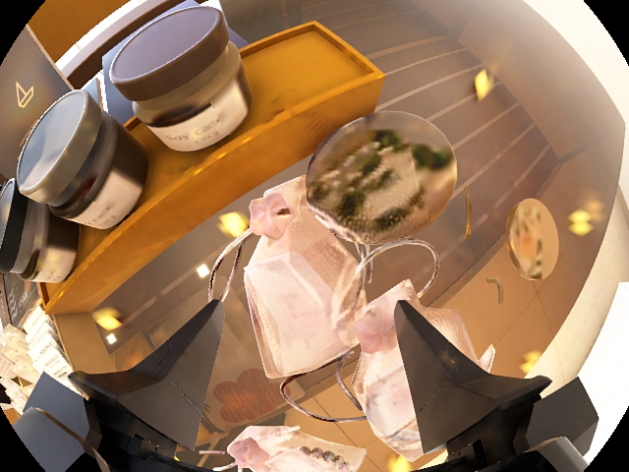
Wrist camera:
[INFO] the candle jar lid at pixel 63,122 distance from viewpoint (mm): 62
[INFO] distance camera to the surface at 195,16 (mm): 72
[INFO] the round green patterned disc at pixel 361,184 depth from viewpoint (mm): 144
